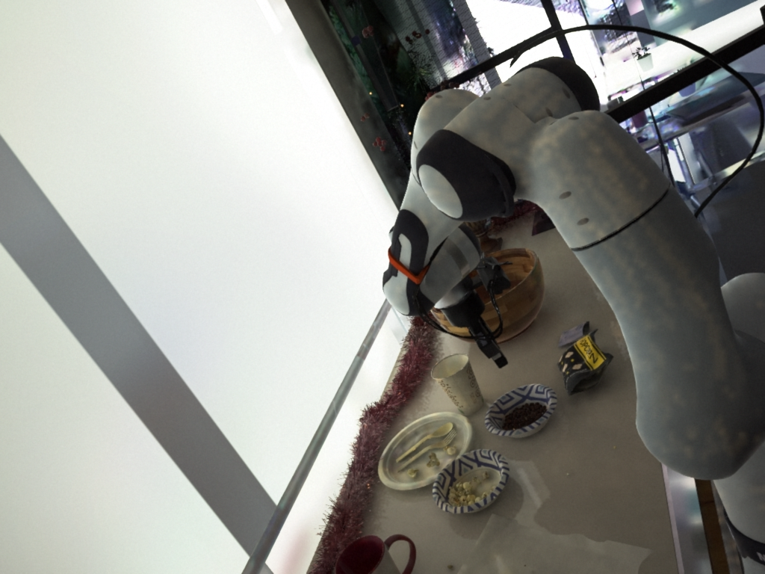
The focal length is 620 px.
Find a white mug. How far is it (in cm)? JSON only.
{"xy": [382, 562], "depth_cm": 94.0}
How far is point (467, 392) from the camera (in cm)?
131.7
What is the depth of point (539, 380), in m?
1.33
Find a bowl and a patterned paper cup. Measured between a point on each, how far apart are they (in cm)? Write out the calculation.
Bowl: at (507, 400), depth ≈ 127.7 cm
Patterned paper cup: at (455, 370), depth ≈ 137.7 cm
Difference across the image ≈ 10.8 cm
Depth difference = 137.7 - 127.7 = 10.0 cm
Total distance = √(difference across the image² + depth difference²) = √(10.8² + 10.0²) = 14.7 cm
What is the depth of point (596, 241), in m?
0.57
